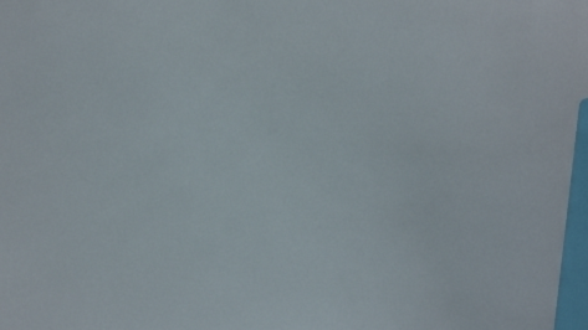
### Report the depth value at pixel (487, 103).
roughly 54.1 cm

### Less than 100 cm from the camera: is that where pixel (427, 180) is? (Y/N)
Y

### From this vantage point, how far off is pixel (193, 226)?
roughly 52.3 cm

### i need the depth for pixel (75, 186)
roughly 53.6 cm

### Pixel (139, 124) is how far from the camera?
roughly 54.8 cm

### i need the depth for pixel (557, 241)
roughly 51.0 cm

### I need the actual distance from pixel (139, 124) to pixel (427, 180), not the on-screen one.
roughly 6.5 cm

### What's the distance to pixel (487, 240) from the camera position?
roughly 51.2 cm

